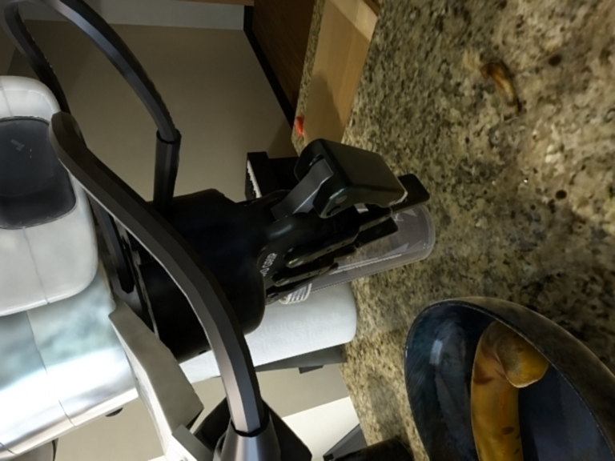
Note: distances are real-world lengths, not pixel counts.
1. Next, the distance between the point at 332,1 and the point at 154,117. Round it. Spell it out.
Seventy centimetres
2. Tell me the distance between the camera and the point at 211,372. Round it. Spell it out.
Fifty centimetres
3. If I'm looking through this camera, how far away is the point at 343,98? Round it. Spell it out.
Sixty-nine centimetres
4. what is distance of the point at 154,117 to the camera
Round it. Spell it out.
Ten centimetres
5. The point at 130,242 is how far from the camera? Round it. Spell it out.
Fourteen centimetres
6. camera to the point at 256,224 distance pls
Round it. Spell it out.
Sixteen centimetres
